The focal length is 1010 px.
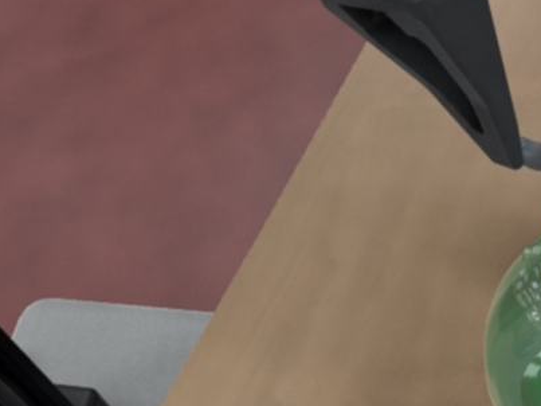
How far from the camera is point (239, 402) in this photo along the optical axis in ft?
1.67

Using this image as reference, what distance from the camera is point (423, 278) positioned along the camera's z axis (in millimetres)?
526

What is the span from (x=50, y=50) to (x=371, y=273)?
56.01 inches

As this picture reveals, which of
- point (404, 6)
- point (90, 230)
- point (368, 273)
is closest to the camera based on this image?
point (404, 6)

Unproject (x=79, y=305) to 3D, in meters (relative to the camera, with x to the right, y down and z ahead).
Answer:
(-0.235, 0.127, 1.260)

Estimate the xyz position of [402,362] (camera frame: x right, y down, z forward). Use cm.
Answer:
(6.6, 8.0, 50.1)

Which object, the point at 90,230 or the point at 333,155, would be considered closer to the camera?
the point at 333,155

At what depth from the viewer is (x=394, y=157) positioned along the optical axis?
577 millimetres

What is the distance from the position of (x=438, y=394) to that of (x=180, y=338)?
0.73m

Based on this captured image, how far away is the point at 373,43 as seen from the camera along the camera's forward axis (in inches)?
12.42

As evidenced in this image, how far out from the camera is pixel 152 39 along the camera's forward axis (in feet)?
5.93

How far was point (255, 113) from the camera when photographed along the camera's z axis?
164.8cm

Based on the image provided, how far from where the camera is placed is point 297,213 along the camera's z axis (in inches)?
22.44

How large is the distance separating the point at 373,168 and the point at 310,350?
0.12 m

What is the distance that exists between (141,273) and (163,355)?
0.34 m

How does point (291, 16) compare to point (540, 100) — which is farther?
point (291, 16)

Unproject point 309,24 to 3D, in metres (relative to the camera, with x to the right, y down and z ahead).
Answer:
(0.067, -0.304, 1.739)

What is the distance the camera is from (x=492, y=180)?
552 millimetres

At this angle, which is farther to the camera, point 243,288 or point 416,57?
point 243,288

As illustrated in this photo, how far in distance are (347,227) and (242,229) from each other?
966 millimetres

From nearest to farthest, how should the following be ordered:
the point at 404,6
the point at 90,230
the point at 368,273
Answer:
1. the point at 404,6
2. the point at 368,273
3. the point at 90,230

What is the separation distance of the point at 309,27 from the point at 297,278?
1.24 metres

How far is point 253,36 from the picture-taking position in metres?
1.75
